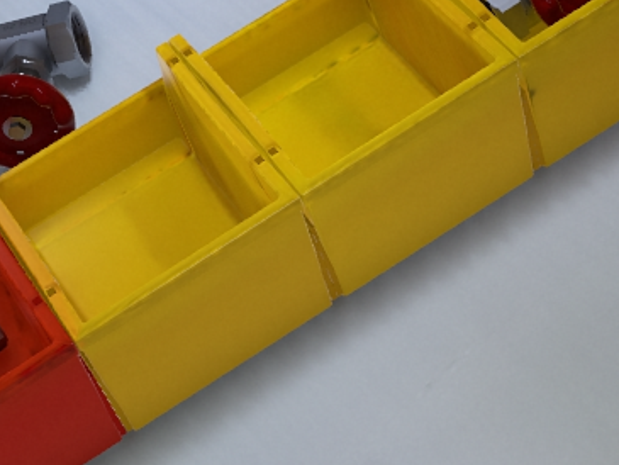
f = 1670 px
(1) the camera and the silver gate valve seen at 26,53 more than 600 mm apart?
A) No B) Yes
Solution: B) Yes
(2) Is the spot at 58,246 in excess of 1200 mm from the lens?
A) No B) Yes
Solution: A) No
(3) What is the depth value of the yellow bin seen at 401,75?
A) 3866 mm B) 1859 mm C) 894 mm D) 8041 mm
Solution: C) 894 mm
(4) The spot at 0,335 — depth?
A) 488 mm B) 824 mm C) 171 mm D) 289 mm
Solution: B) 824 mm
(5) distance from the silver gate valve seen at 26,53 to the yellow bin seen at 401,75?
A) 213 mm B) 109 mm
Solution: A) 213 mm
